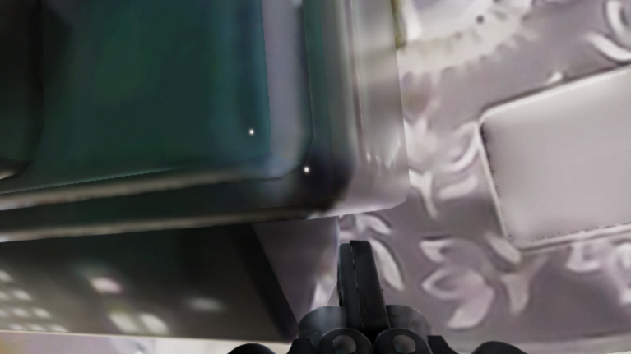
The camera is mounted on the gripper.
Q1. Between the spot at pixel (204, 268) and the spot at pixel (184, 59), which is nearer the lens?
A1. spot at pixel (184, 59)

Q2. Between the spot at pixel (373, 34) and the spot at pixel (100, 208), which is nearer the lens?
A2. spot at pixel (100, 208)

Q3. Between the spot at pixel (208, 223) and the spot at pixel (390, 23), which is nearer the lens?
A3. spot at pixel (208, 223)

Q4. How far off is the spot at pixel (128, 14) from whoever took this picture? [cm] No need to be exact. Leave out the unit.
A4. 8

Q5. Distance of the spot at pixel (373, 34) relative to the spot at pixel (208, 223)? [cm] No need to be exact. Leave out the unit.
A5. 9

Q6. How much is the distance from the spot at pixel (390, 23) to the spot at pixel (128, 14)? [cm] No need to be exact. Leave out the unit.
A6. 15

